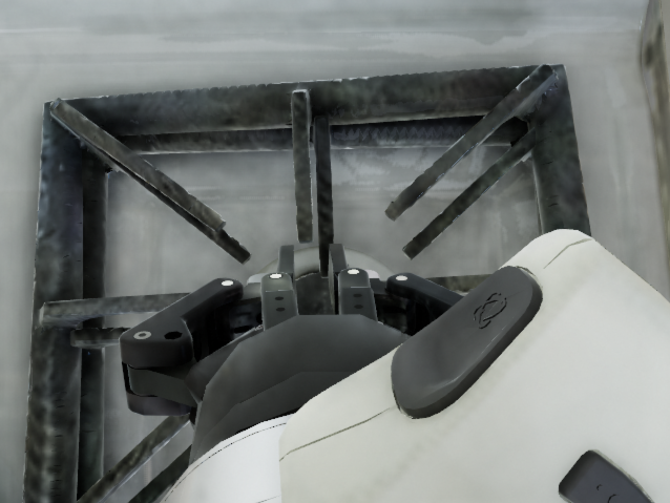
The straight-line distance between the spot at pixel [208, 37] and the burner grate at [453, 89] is 132 mm.
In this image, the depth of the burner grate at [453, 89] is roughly 362 mm.
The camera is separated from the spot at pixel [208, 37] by 387 mm.
